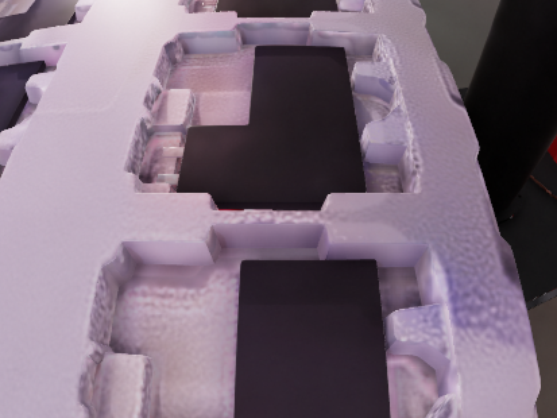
Query: Need depth of the point at (132, 326) from the camera. Measure in m. Answer in JSON.
Result: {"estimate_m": 0.111}
Query: What's the distance from my viewpoint to the point at (259, 80)? Measure in m. Answer in JSON.
Result: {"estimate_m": 0.159}
Query: Quick one: the point at (403, 89) nearer the lens than the point at (211, 364)? Answer in JSON.
Result: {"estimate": false}
Query: Does the point at (185, 281) fall at a range of less than 0.3 m from the camera? Answer in JSON.
Result: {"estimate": true}
Query: depth of the point at (189, 84)
Measure in m. Answer in JSON.
Result: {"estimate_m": 0.165}
Query: Camera distance of the point at (533, 51)? Measure in m. Answer in JSON.
Result: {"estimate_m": 0.427}
